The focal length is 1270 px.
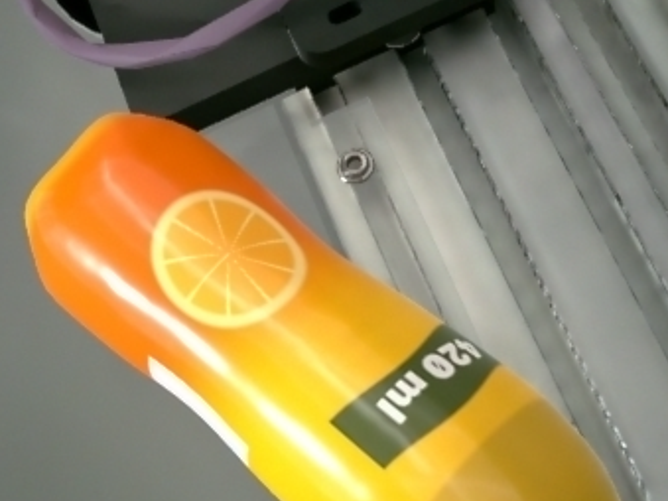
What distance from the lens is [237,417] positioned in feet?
1.056

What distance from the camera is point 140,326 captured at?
13.14 inches

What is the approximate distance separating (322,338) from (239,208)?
0.046 m

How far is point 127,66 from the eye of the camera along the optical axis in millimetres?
392

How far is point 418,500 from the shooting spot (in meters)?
0.295

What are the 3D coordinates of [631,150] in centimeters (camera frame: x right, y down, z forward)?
(8.7, -2.9, 39.0)

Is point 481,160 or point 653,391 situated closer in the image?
point 653,391

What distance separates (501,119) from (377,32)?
0.048 meters

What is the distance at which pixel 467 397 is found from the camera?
0.305 meters

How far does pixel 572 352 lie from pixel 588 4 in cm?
12.7

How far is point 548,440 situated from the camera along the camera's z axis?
304 millimetres

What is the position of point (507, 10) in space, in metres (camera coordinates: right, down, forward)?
(0.055, -0.077, 0.425)

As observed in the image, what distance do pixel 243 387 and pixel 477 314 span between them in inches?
3.54

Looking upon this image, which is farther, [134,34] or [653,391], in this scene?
[134,34]

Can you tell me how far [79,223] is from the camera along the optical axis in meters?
0.339

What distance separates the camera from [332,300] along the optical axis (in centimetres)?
32.1

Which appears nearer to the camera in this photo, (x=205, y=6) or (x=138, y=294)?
(x=138, y=294)
